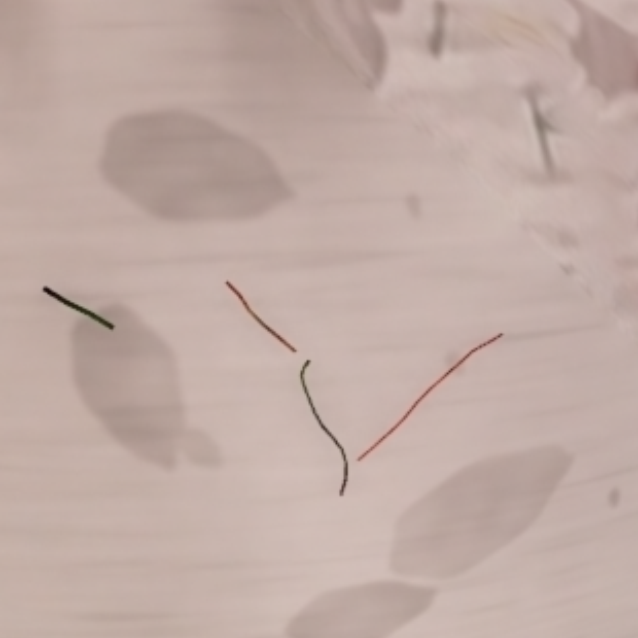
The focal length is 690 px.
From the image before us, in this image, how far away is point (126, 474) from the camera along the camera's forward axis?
7.03 inches

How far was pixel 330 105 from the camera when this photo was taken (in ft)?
0.57

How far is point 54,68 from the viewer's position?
0.16 meters

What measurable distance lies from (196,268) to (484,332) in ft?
0.27

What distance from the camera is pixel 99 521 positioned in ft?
0.59

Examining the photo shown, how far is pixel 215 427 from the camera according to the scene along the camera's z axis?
181 mm

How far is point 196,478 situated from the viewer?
18.3cm

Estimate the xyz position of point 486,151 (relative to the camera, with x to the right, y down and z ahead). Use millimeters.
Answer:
(48, -45, 185)

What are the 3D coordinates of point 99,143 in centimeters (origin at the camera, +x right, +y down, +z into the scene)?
(-5.5, -4.4, 16.2)

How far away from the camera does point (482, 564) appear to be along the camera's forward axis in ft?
0.68

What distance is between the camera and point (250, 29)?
0.17m

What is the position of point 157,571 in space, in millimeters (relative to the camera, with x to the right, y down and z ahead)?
(-42, 73, 186)

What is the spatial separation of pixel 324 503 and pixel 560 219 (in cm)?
10.4

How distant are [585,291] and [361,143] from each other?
3.27 inches

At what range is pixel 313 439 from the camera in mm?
188
